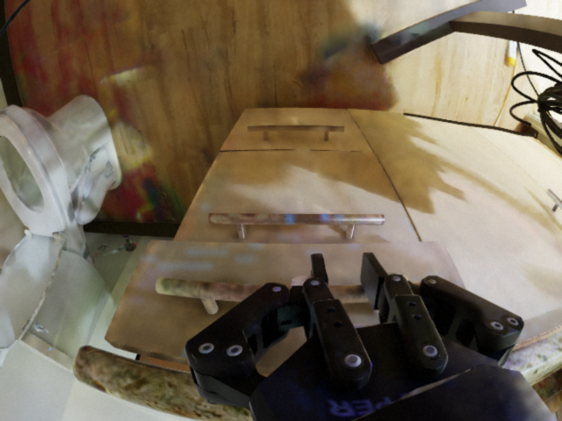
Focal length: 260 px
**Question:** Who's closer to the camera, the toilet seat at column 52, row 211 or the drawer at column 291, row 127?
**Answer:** I'd say the drawer.

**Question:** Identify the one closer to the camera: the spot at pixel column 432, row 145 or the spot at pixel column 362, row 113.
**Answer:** Closer: the spot at pixel column 432, row 145

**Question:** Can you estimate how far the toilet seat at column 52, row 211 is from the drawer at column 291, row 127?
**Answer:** Around 29.5 in.

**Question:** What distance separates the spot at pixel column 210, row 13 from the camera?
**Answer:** Roughly 24.1 in from the viewpoint.

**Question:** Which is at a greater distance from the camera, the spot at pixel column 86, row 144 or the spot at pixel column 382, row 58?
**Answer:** My answer is the spot at pixel column 86, row 144.

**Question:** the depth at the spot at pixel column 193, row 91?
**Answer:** That's 30.5 in.

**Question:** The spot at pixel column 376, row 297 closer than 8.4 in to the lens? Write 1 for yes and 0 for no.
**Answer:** 1

